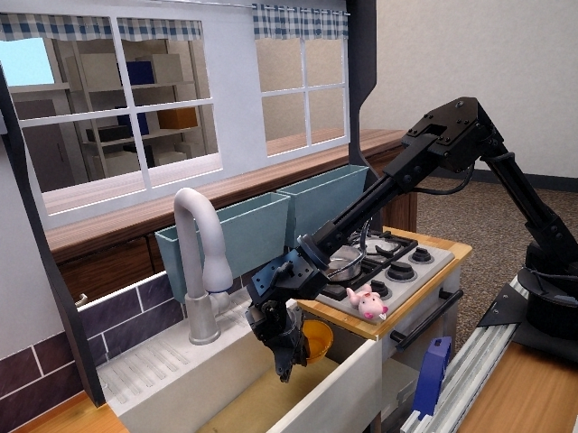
the pink stuffed pig at column 372, row 311 distance from lens	0.58 meters.
the faucet lever at column 222, row 300 depth	0.61 meters.
closest between the faucet spout at column 189, row 197 and the stove knob at column 402, row 273	The faucet spout.
which nearer the surface at column 414, row 336 vs the surface at column 538, row 236	The surface at column 538, row 236.
farther one between the surface at column 0, row 364 and the surface at column 483, row 344	The surface at column 483, row 344.
nearer item, the surface at column 517, row 351 vs the surface at column 491, row 236	The surface at column 517, row 351.
